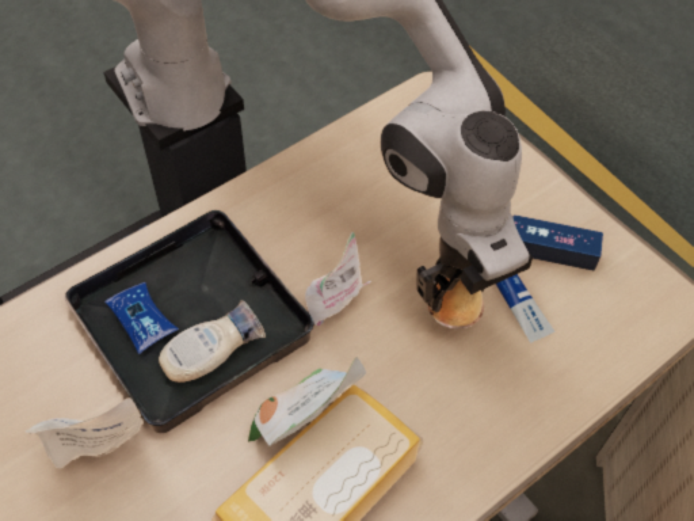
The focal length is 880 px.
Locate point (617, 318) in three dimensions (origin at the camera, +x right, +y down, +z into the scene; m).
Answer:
(0.414, 0.088, 1.349)

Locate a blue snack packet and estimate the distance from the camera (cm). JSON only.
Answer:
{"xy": [140, 331], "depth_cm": 129.2}

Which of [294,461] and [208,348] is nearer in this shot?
[294,461]

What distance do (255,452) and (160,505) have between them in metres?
0.14

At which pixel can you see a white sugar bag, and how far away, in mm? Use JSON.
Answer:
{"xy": [90, 436], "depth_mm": 1112}

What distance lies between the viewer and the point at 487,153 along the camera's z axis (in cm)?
99.6

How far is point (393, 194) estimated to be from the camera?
1.48 metres

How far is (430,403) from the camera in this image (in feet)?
4.14

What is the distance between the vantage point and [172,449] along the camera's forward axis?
121.5 cm

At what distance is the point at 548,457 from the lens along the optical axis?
1219 millimetres

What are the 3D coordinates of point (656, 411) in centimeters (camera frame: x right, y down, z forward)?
(58.0, 28.3, 165.3)

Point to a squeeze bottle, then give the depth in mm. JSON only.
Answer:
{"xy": [190, 343], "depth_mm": 1253}

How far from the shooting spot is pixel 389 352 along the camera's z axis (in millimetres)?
1308

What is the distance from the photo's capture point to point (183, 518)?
3.808 feet

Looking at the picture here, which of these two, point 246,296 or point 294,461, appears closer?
point 294,461

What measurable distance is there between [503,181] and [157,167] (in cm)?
85.4

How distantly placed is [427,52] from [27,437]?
0.75 m

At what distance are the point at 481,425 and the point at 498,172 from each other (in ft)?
1.34

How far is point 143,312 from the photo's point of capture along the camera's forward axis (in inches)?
51.45

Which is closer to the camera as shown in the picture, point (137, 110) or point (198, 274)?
point (198, 274)
